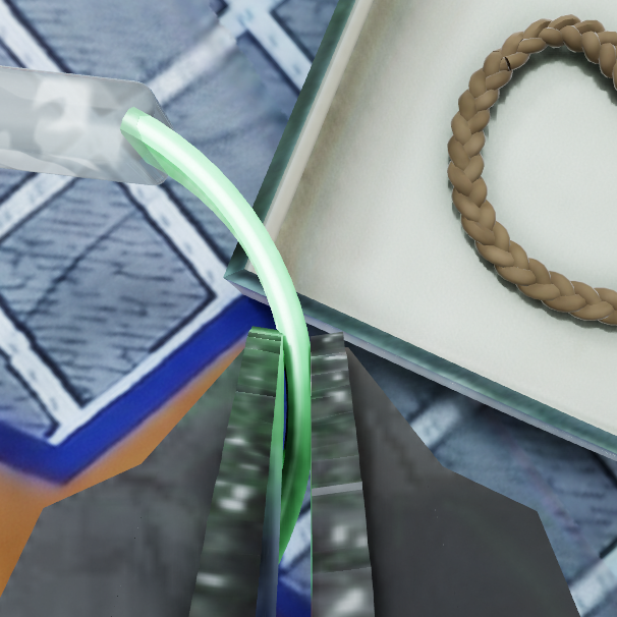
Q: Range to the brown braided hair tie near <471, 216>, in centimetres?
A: The camera is 13.1 centimetres from the brown braided hair tie near <471, 216>.
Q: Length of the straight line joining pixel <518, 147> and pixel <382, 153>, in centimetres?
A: Best guess: 2.7 centimetres.
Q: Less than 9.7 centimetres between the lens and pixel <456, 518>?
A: Yes.
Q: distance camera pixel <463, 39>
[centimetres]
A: Maybe 13.9 centimetres.
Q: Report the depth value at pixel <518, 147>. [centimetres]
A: 13.8 centimetres, roughly.
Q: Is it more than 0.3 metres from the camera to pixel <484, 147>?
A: No.
